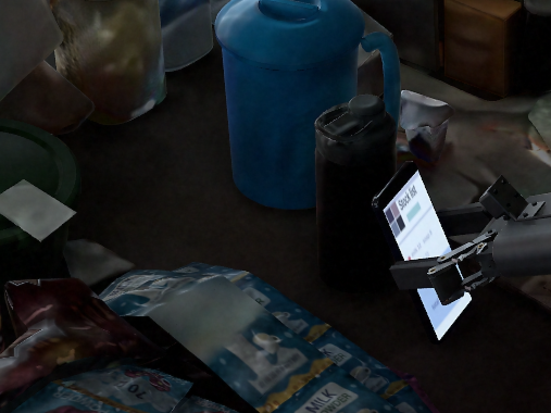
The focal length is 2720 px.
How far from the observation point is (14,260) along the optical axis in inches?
97.73

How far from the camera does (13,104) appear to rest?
2666 mm

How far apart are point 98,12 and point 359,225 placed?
0.377m

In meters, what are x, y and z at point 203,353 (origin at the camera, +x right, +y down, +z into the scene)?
(-0.062, 0.126, 2.335)

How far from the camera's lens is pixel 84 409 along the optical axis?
226.1 centimetres

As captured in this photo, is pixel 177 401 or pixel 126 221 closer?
pixel 177 401

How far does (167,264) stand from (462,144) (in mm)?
336

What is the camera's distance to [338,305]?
8.180 feet

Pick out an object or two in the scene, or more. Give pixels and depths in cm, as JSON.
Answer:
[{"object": "jar", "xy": [102, 40], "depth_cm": 265.1}, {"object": "mobile phone", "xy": [395, 200], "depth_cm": 238.8}, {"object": "blue sachet strip", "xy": [186, 303], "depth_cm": 237.3}]

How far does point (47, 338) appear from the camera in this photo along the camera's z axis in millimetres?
2311

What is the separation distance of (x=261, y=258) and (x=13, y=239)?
0.797 feet

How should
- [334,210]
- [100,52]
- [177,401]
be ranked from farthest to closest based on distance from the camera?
1. [100,52]
2. [334,210]
3. [177,401]

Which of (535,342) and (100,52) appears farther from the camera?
(100,52)

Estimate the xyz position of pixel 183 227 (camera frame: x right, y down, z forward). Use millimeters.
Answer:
(-88, 20, 2590)

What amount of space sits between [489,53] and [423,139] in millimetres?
155

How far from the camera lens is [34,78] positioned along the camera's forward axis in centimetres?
270.0

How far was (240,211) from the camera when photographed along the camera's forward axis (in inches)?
102.68

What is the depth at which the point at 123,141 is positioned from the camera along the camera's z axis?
8.862 ft
